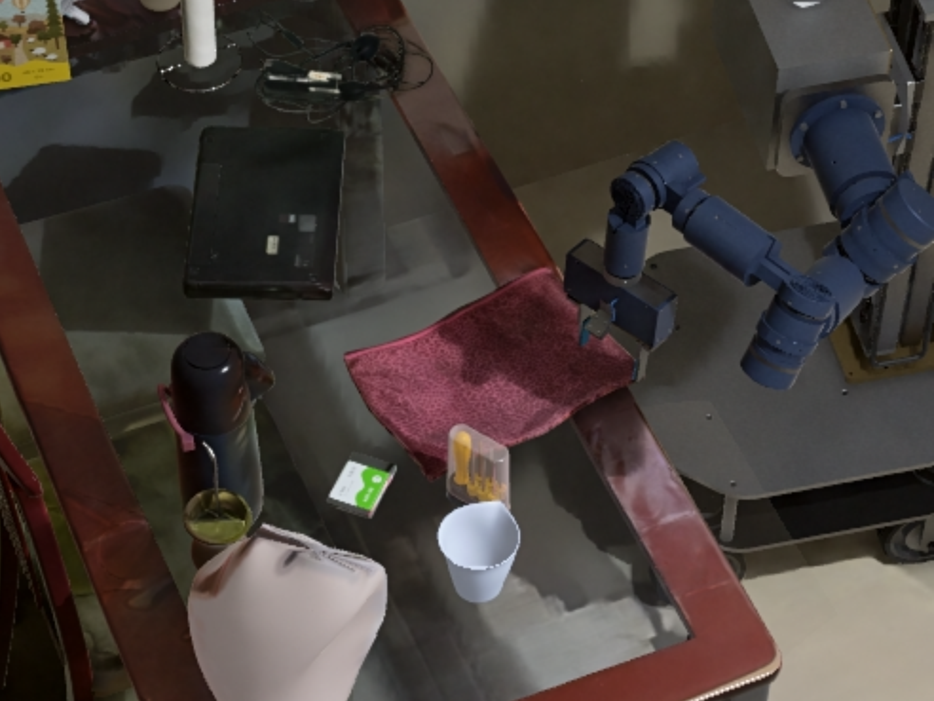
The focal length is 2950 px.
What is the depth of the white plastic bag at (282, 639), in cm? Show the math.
Actual size: about 24.9 cm
Endpoints: (188, 597), (358, 673)
Size in pixels = sqrt((358 - 188)^2 + (673 - 597)^2) = 186 px
Depth = focal length * actual size / size in pixels = 2950 * 24.9 / 186 = 394.9 cm
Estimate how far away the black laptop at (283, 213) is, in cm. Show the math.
Actual size: about 19.0 cm
Endpoints: (216, 209), (339, 218)
Size in pixels = sqrt((339 - 216)^2 + (218 - 209)^2) = 123 px
Depth = focal length * actual size / size in pixels = 2950 * 19.0 / 123 = 455.7 cm
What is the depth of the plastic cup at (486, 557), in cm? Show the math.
Actual size: about 12.8 cm
Endpoints: (467, 505), (499, 592)
Size in pixels = sqrt((499 - 467)^2 + (592 - 505)^2) = 93 px
Depth = focal length * actual size / size in pixels = 2950 * 12.8 / 93 = 406.0 cm
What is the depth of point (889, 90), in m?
4.120
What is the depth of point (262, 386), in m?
3.987
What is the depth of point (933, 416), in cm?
475.8
